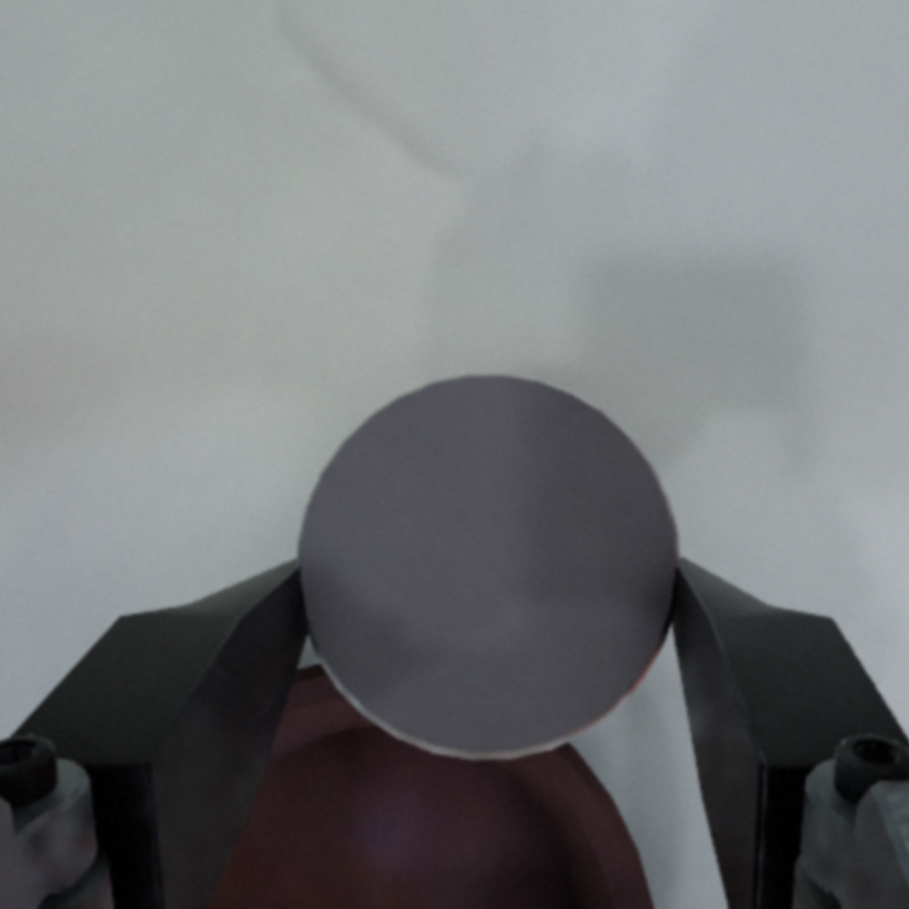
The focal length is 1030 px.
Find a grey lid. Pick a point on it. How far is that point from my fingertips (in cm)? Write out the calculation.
Where the fingertips would meet: pixel (492, 571), depth ≈ 13.8 cm
Grey lid: pixel (486, 642), depth ≈ 12.4 cm
Forward = object depth − fingertip depth = 12.4 − 13.8 = -1.4 cm
Right of the fingertips ≈ 0.0 cm
Down from the fingertips ≈ 0.6 cm
Distance = √(forward² + right² + down²) = √((-1.4)² + 0.0² + 0.6²) = 1.5 cm
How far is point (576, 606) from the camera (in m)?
0.125
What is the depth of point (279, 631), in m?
0.116
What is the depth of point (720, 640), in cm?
9.7
